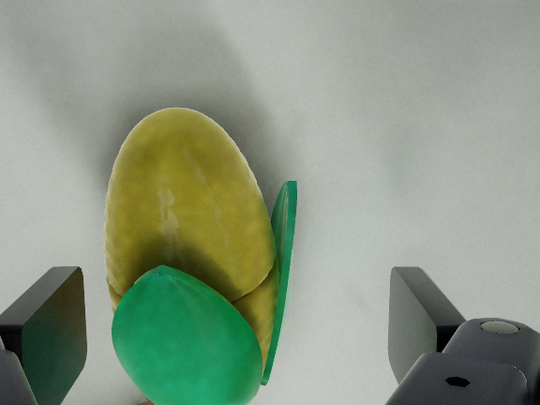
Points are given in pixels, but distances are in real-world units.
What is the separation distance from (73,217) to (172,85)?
0.045m

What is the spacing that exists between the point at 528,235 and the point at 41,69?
12.8 cm

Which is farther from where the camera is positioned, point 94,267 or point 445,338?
point 94,267

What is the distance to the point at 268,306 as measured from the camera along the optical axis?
148 mm

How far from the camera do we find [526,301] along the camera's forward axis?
19.0 centimetres

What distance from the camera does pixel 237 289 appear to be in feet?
0.452

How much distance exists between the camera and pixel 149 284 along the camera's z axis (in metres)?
0.126

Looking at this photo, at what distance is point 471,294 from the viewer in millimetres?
188

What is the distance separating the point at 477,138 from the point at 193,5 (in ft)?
0.242

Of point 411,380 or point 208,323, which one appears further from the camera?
point 208,323

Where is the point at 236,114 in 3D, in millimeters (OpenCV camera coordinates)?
(-8, -20, 157)

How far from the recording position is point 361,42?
14.9cm

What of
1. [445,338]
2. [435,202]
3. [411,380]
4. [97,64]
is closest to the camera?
[411,380]

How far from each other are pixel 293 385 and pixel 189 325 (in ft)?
0.267

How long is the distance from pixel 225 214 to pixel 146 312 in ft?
0.081

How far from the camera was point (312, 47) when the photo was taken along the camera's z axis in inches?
5.88

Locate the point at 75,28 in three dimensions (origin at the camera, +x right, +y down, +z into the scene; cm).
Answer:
(-4.2, -3.8, 14.5)

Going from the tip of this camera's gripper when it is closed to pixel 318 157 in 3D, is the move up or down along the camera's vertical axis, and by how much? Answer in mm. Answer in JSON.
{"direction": "up", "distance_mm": 34}

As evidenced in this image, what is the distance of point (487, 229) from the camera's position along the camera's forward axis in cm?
17.7

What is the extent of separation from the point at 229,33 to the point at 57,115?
4.5 cm

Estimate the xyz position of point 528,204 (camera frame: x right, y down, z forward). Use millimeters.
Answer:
(66, 1, 173)

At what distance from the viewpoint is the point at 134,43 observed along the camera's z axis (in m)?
0.147

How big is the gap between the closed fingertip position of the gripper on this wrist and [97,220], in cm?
4.7

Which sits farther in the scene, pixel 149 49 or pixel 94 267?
pixel 94 267

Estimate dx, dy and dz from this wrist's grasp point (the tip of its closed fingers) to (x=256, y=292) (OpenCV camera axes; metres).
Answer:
(0.004, -0.004, -0.005)

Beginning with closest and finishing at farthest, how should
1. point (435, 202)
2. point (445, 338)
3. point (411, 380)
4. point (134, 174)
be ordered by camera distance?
point (411, 380), point (445, 338), point (134, 174), point (435, 202)

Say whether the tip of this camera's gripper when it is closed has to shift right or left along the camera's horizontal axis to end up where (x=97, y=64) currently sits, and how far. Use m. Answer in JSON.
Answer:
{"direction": "left", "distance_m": 0.031}
